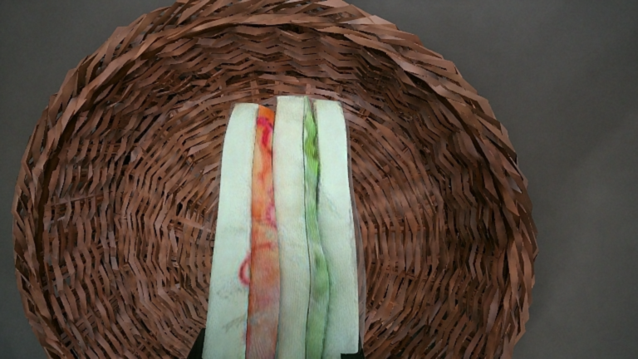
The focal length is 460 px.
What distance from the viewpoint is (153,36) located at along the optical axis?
0.790 ft

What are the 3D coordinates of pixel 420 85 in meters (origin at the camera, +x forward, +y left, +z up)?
(0.241, -0.053, 0.049)

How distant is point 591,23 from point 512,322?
7.00 inches

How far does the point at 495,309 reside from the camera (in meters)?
0.255

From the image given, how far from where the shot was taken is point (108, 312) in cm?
30.7

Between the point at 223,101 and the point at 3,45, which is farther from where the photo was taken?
the point at 3,45

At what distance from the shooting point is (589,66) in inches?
10.73

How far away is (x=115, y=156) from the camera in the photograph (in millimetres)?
296

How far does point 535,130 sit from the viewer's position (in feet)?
0.926

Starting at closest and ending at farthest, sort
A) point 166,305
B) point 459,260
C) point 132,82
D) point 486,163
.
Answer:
point 486,163 → point 132,82 → point 459,260 → point 166,305

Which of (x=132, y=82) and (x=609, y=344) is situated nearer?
(x=132, y=82)

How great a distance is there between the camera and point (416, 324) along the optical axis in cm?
29.8

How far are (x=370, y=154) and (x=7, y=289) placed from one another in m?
0.290

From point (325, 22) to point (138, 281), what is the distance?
21.0cm

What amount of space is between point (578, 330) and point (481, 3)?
0.709 feet

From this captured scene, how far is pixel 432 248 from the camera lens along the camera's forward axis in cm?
28.9

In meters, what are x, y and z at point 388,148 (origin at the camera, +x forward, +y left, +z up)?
(0.283, -0.043, 0.019)
